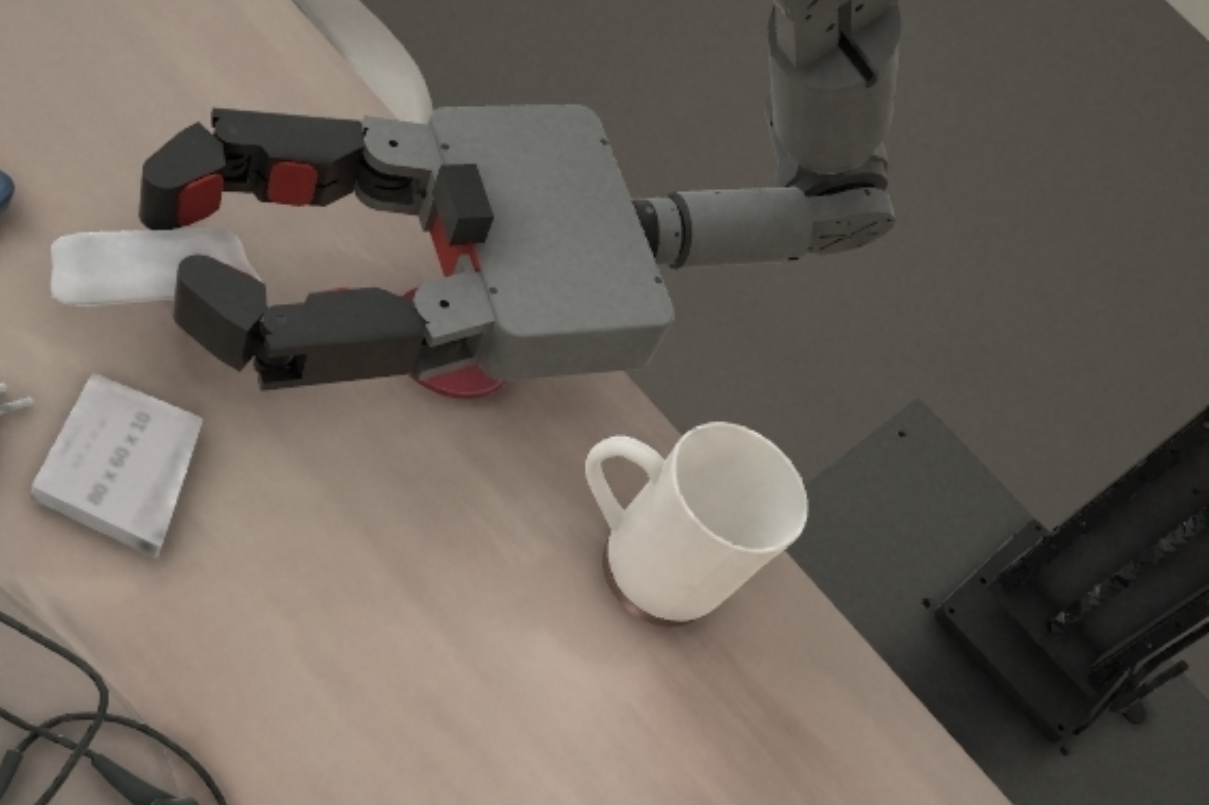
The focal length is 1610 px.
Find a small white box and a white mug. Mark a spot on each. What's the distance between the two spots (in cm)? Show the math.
Small white box: at (139, 446), depth ≈ 90.4 cm
White mug: at (718, 510), depth ≈ 100.2 cm
Difference in the image plane ≈ 33.8 cm
Depth difference = 100.2 - 90.4 = 9.8 cm
Straight-line distance = √(difference in the image plane² + depth difference²) = √(33.8² + 9.8²) = 35.2 cm
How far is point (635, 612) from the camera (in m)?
0.986
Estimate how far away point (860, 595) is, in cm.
152.8
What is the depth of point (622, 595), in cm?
98.6
